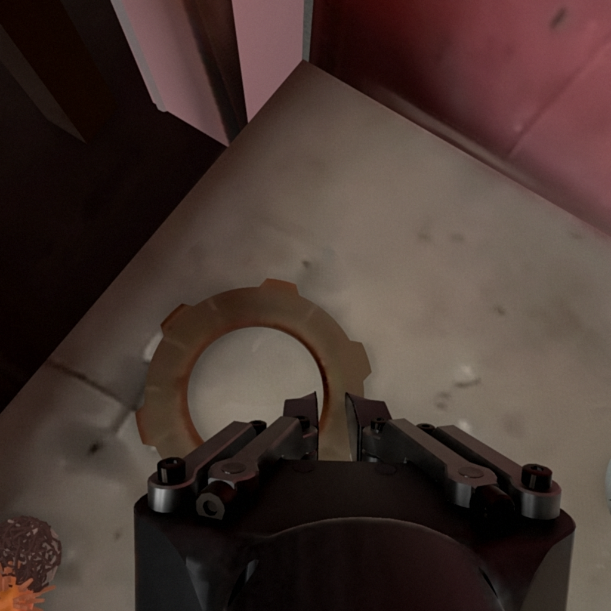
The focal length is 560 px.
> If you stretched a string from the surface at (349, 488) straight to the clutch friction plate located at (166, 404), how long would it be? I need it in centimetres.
12.4 cm
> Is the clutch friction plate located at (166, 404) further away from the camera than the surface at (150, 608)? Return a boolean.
true
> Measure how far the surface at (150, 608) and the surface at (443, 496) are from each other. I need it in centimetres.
6.6 cm
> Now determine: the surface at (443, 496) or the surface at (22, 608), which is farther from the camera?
the surface at (22, 608)
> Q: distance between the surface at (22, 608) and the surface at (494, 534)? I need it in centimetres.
17.5 cm
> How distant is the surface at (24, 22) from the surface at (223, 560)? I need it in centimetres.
30.3 cm
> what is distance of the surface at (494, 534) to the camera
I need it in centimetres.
11.0 cm
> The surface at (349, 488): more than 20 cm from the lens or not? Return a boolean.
false
